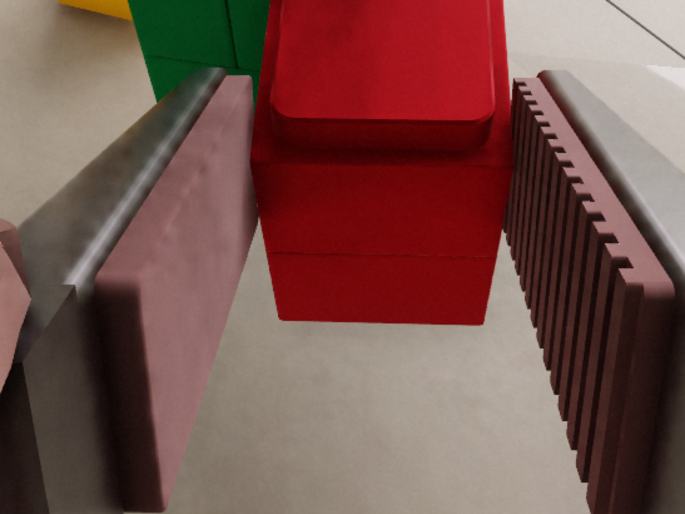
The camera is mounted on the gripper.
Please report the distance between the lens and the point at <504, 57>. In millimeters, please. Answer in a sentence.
The distance from the camera to the point at <504, 57> is 116mm.

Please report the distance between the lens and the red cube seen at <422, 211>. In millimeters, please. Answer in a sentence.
The distance from the camera to the red cube seen at <422, 211> is 114mm.

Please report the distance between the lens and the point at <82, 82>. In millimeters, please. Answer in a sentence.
The distance from the camera to the point at <82, 82> is 212mm.

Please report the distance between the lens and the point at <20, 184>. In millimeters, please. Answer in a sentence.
The distance from the camera to the point at <20, 184> is 196mm.

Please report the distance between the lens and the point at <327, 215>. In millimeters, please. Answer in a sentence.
The distance from the camera to the point at <327, 215> is 116mm.

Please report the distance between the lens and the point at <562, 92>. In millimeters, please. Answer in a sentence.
The distance from the camera to the point at <562, 92> is 98mm.

